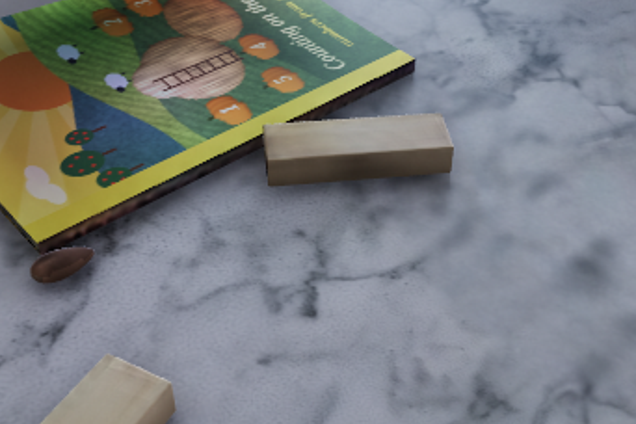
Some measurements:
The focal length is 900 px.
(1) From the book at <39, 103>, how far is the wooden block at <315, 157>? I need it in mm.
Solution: 121 mm
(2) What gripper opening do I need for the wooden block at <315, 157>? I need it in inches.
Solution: 1.0 in
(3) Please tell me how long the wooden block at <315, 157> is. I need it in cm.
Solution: 7.6 cm
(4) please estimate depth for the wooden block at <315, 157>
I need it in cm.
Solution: 35.7 cm
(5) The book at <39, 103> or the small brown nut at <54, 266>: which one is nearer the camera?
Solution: the small brown nut
